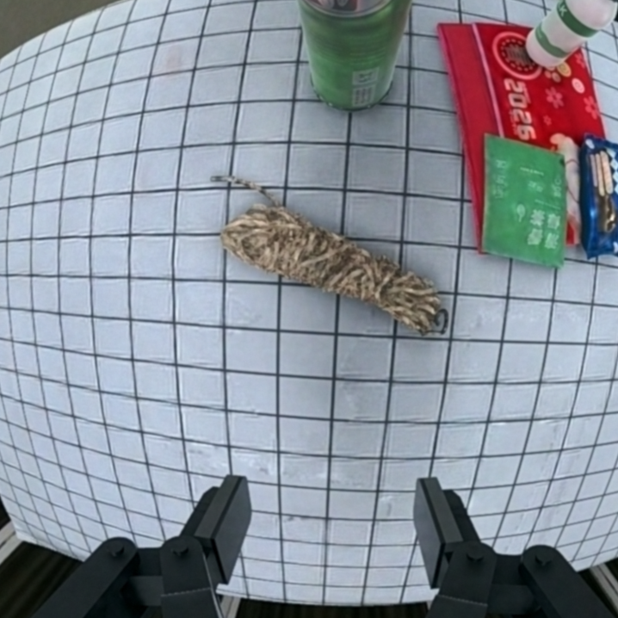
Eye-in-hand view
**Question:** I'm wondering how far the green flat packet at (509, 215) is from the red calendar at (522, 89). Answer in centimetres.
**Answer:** 11.7 cm or so.

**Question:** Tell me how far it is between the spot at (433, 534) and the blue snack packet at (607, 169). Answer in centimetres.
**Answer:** Close to 30.5 cm.

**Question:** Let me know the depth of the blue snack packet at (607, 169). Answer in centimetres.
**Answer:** Looks like 21.3 cm.

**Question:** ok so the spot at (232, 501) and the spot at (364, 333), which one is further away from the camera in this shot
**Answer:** The farther one is the spot at (364, 333).

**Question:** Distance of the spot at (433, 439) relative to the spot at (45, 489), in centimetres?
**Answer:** Somewhere around 48.9 cm.

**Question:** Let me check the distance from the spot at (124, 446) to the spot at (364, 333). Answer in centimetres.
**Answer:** ~27.0 cm

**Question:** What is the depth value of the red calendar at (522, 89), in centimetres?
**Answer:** It's 23.0 cm away.

